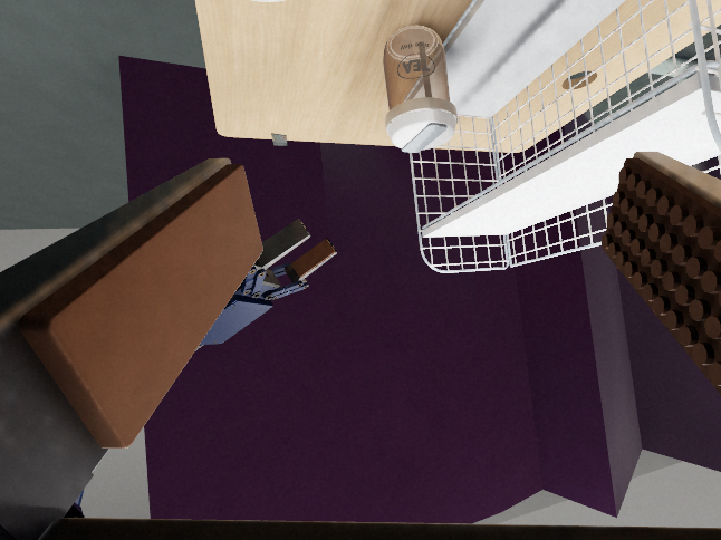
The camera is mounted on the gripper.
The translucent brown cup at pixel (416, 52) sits 17.4 inches from the camera.
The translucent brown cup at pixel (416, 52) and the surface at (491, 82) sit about 6.2 inches from each other.
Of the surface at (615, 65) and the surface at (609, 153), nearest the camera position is the surface at (609, 153).
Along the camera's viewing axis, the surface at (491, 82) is 21.5 inches out.
